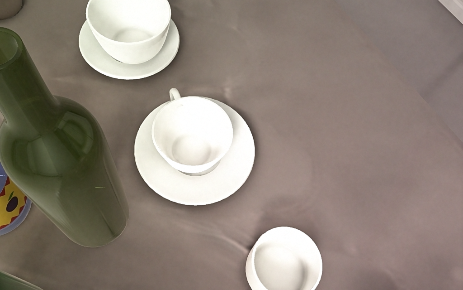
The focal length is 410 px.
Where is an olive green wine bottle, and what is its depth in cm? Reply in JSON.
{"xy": [82, 203], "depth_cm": 32.2}
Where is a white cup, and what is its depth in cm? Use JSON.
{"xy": [190, 123], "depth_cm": 50.2}
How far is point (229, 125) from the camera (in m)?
0.463
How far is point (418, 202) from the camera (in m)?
0.516
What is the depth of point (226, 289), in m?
0.443
